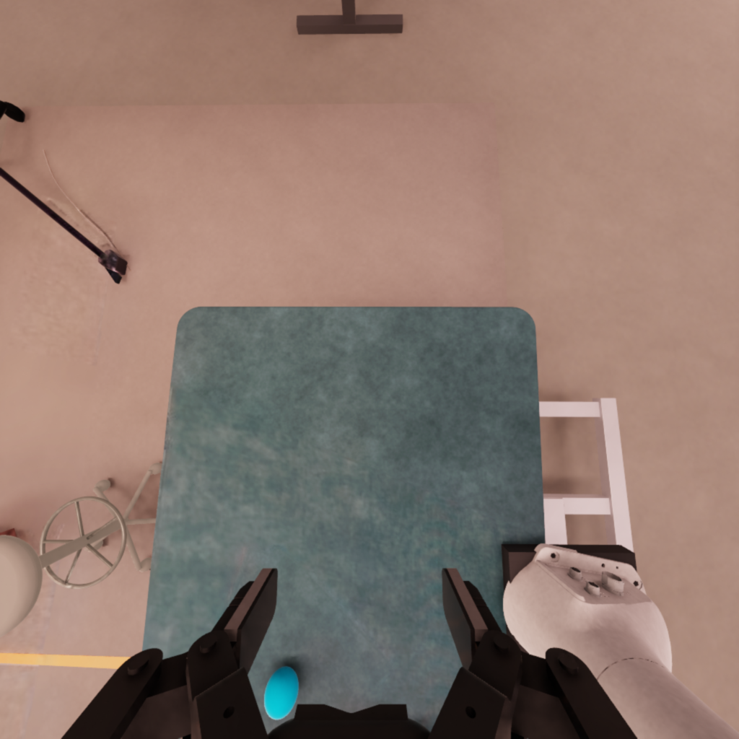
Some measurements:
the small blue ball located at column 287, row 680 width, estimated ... 4.9 centimetres.
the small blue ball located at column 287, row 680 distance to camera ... 38.1 centimetres.
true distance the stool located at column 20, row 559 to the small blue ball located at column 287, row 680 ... 86.4 centimetres.
